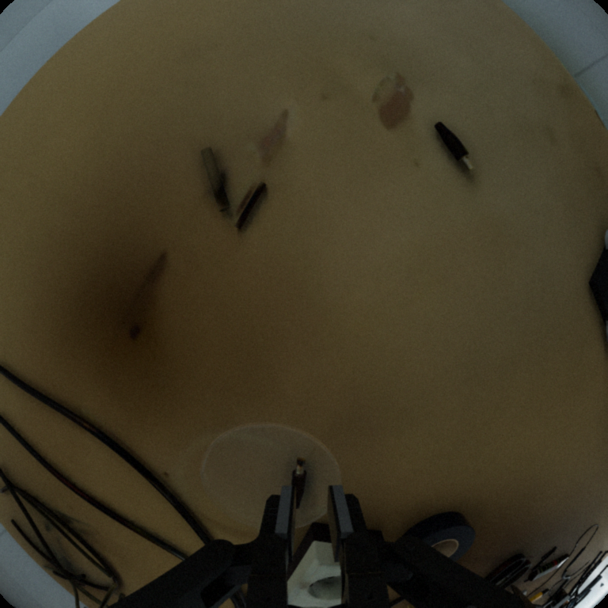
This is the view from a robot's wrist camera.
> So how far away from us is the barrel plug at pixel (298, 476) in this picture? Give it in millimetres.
157 mm, roughly.
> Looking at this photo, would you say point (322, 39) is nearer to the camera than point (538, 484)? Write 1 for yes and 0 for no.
1
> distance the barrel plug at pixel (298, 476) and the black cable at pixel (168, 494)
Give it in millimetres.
I'd say 101 mm.
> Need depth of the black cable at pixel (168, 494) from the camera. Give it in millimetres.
163 mm or so.
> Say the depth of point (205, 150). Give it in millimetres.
That's 150 mm.
